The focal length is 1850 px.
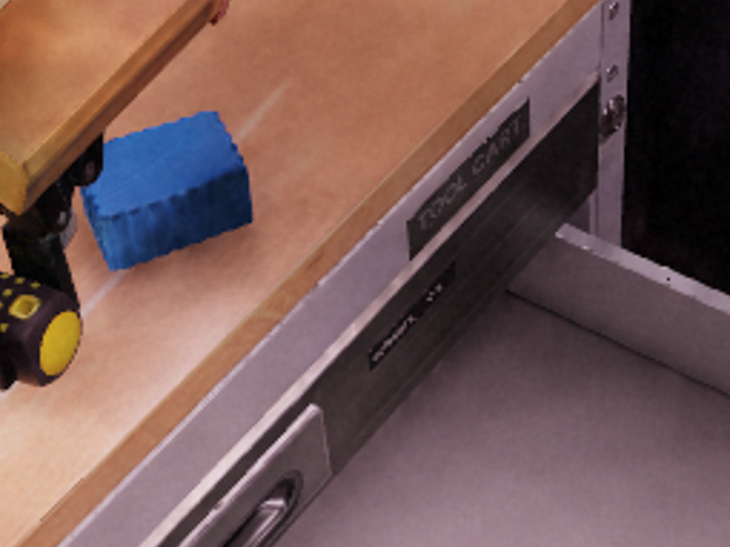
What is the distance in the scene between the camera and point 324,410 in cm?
79.0

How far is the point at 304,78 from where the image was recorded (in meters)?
0.809

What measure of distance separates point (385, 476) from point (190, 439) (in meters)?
0.222

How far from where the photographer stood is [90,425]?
2.242 ft

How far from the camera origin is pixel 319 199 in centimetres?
75.7

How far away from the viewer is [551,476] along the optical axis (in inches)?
35.96

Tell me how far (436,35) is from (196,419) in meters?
0.218

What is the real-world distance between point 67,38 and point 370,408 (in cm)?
39.4

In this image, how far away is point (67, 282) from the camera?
623 millimetres

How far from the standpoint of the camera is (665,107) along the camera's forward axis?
1.311 metres

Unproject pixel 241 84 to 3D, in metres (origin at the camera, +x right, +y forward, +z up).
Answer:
(-0.054, 0.810, 0.083)

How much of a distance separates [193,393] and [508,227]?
21.8 cm

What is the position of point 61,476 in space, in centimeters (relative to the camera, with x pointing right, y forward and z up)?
(-11.0, 66.8, -7.4)

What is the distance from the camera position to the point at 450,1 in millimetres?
838

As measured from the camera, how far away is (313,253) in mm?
739

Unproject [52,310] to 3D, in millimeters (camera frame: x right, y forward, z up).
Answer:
(-104, 610, -12)
